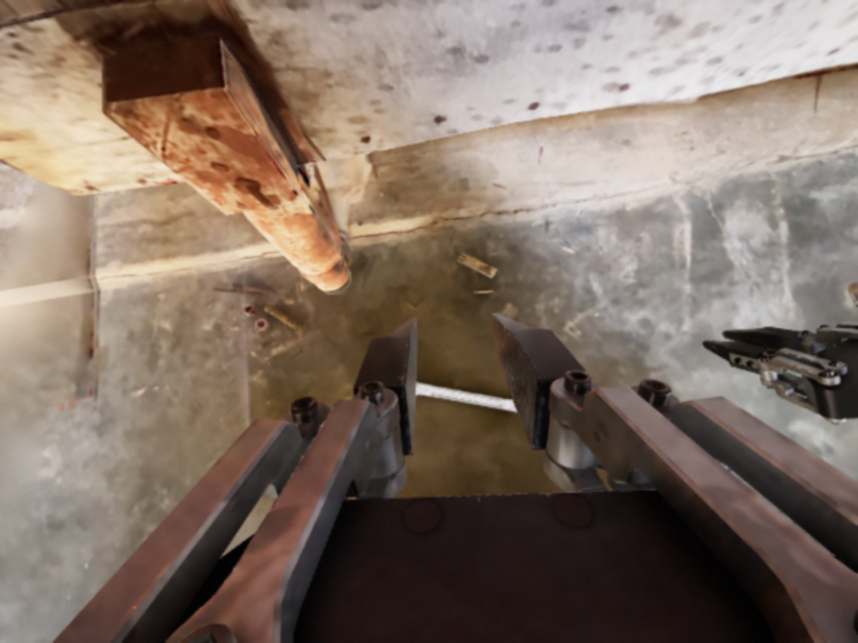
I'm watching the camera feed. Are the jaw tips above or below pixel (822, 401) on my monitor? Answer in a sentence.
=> The jaw tips appear above pixel (822, 401) in the photo.
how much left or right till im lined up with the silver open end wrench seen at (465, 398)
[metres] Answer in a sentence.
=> The left/right gap between the gripper fingers and the silver open end wrench seen at (465, 398) measures 0.039 metres right.
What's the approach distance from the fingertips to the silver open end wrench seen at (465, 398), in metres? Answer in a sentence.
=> Depth-wise, along the approach, the silver open end wrench seen at (465, 398) lies in front of the fingers by 0.244 metres.
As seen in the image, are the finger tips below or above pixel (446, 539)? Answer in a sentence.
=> In the image, the finger tips are above pixel (446, 539).
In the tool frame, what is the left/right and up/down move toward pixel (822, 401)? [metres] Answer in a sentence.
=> The in-plane displacement from the gripper axis to pixel (822, 401) amounts to 0.262 metres right and 0.087 metres down.
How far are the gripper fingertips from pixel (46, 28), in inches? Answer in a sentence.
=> From the end effector fingertips to pixel (46, 28) it is 9.4 inches.
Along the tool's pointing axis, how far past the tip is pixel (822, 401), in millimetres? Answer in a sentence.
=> Counting only the direction the gripper points, pixel (822, 401) is ahead of the jaw tips by 68 millimetres.
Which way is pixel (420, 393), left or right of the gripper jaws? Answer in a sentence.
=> To reach pixel (420, 393), the hand has to go left.
